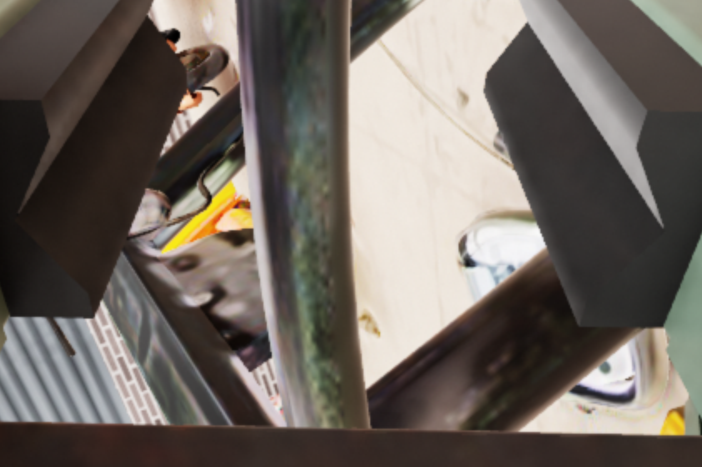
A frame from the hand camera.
The along-axis distance from the fingertips to the point at 199,331 works out to 68 millimeters.
The approach depth from the fingertips to the point at 359,19 is about 238 millimeters.
Aligning the TCP with the point at 359,19 requires a shift to the right.
With the gripper as reference, the point at 199,331 sits to the left.
